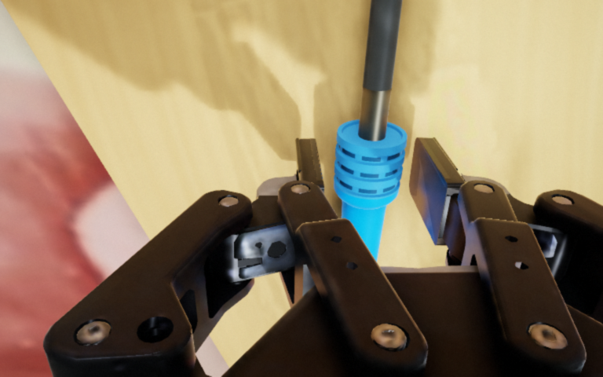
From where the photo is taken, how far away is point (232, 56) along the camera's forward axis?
161mm

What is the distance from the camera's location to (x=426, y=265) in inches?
8.09

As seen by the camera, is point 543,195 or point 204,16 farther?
point 204,16

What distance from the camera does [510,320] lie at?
0.08 m

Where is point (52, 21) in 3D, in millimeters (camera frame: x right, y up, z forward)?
(-81, 54, 154)

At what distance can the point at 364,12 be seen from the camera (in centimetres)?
15.5

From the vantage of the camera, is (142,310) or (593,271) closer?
(142,310)

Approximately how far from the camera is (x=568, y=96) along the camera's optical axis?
0.561 ft

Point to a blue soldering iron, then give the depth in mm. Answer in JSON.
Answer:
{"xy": [358, 165], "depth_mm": 156}

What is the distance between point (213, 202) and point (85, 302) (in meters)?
0.04

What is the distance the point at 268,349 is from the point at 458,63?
0.412 ft

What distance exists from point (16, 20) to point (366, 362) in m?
0.15

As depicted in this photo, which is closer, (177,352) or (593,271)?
(177,352)

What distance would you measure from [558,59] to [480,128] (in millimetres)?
34

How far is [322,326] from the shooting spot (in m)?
0.08

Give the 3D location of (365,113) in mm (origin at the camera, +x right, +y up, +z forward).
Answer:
(21, 25, 154)

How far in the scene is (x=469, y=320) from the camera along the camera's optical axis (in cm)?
8.6

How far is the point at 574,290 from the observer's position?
0.411ft
